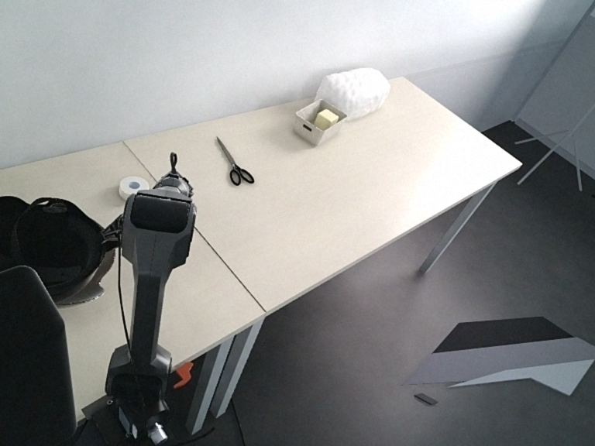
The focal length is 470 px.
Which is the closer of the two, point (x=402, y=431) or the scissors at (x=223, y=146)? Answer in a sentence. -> The scissors at (x=223, y=146) are in front.
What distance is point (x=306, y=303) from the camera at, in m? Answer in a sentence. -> It's about 2.10 meters away.
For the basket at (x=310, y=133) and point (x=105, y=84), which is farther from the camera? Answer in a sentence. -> It would be the basket at (x=310, y=133).
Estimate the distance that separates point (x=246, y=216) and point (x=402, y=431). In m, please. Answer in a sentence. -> I get 1.11 meters.
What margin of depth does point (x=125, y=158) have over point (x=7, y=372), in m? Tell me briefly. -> Something like 1.06 meters.
